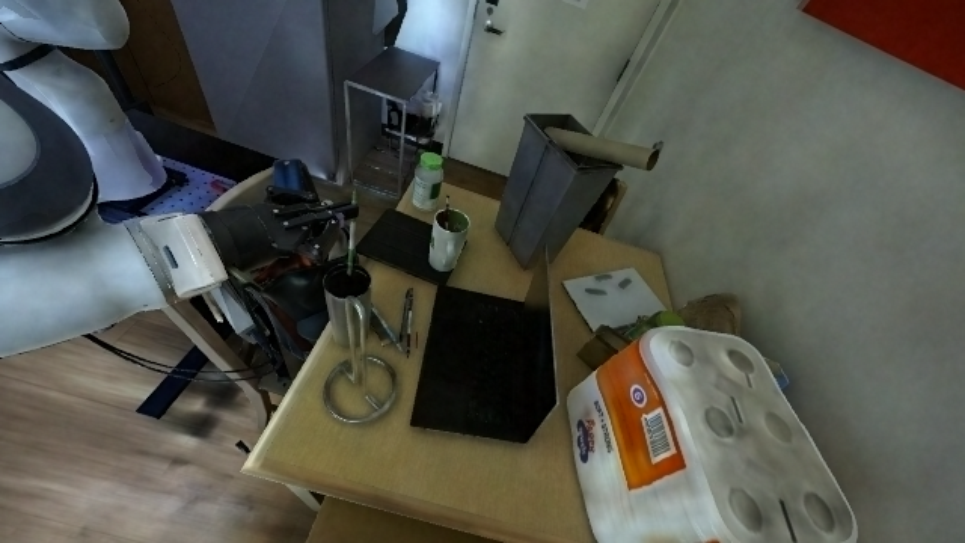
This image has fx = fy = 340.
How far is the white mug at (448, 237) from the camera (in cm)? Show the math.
Actual span ~ 15.9 cm
Edge pixels: (442, 271), (454, 209)
Span in pixels = sqrt((454 - 442)**2 + (271 - 209)**2) = 63 px
Distance from the camera = focal length * actual span / span in pixels = 340 * 15.9 / 63 = 85.8 cm
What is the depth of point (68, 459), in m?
1.060
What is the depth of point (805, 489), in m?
0.452
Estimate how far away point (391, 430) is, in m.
0.636
